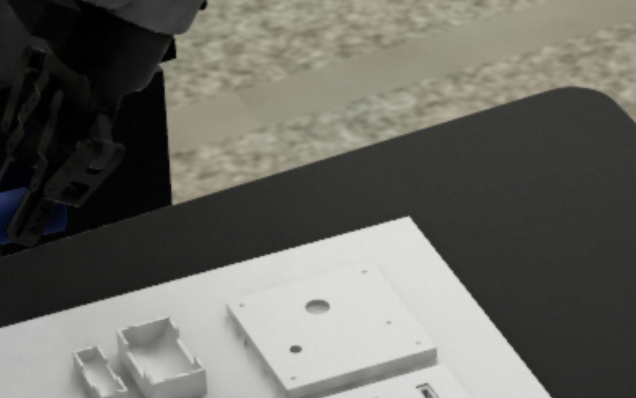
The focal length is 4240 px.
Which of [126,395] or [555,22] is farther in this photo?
[555,22]

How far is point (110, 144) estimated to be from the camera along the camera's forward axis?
2678 millimetres

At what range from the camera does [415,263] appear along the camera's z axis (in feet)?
9.517

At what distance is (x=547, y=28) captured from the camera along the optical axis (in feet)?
14.875

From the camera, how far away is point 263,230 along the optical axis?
2950 millimetres

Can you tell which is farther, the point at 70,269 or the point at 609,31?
the point at 609,31

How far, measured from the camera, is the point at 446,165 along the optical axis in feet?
9.868

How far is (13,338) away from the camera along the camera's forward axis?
2.846 meters

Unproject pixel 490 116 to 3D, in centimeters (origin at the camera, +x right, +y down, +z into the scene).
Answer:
(12.4, -5.9, 305.7)

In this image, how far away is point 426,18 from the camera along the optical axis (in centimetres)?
455.8

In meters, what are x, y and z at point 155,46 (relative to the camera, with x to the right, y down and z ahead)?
(-0.103, -0.097, 2.688)

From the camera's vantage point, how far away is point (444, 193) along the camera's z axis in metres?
2.980

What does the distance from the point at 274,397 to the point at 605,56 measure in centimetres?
175.7

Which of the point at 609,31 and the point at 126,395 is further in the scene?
the point at 609,31

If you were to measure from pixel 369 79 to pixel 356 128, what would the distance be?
0.093 m

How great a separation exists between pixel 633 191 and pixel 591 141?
70 mm

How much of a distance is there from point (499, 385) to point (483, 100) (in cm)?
165.6

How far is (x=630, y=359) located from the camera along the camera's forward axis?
2813mm

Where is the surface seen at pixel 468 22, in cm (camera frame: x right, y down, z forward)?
(16.2, -19.0, 455.0)

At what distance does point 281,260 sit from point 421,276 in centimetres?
9.9

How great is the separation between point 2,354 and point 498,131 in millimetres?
428
